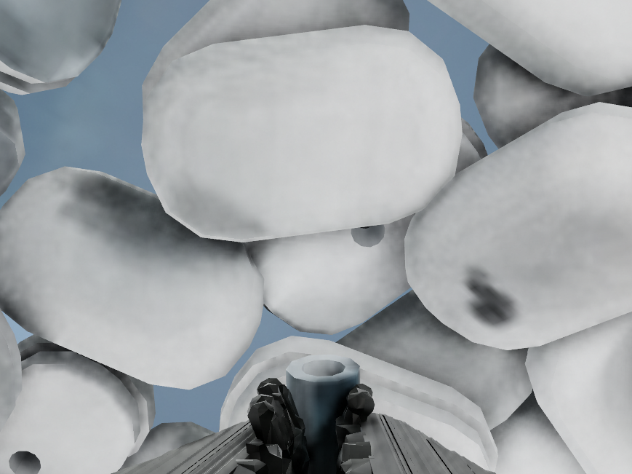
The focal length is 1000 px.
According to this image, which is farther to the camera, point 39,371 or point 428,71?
point 39,371

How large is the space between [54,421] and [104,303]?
2.1 centimetres

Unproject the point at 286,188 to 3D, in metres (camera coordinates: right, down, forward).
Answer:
(-0.003, -0.005, 0.100)

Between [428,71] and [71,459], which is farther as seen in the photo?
[71,459]

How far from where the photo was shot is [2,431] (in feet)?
0.41

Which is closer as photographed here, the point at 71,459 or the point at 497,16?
the point at 497,16

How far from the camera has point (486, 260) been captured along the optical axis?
0.10 m

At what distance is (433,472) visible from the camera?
0.05m

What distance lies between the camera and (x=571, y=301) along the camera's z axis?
0.319 ft

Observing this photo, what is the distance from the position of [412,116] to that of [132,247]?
0.04 metres

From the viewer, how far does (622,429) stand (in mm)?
109

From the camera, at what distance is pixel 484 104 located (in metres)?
0.11

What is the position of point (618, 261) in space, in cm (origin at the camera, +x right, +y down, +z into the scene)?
(2.8, 0.2, 9.1)

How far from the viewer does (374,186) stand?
0.330 ft

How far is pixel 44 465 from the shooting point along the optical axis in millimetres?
126

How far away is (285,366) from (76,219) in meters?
0.03

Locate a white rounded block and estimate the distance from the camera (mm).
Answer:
(382, 136), 99 mm
